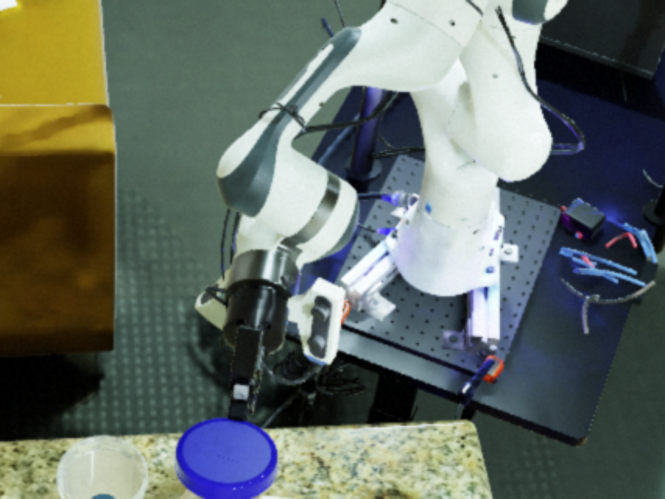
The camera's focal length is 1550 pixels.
> Estimate the distance from the camera to the small black box @ (572, 215).
A: 1.25 m
B: 5.64 m
C: 2.65 m
C
> Need the closer of the point at (298, 245) and the point at (510, 368) to the camera.
A: the point at (510, 368)
B: the point at (298, 245)
B
> How far off is the point at (197, 437) from whoever took this picture?
A: 0.60 m
B: 1.02 m
C: 2.96 m
D: 1.74 m
D
> Depth estimate for the point at (591, 240), please.
A: 3.88 m
B: 2.66 m
C: 5.65 m
B
> how far the point at (197, 437) from the small black box @ (572, 215)
A: 2.05 m
B: 1.10 m
B
> Give the depth of the point at (559, 426) relative to the camera.
A: 2.39 m
B: 5.11 m
A
> How far from the camera would you say the point at (591, 339) is?
A: 2.51 m
B: 0.53 m
C: 0.24 m
D: 1.15 m
A
> Taking depth into account, what's the distance between the point at (516, 340) and the point at (510, 368)?
A: 0.06 m
B: 0.25 m
C: 0.12 m
A
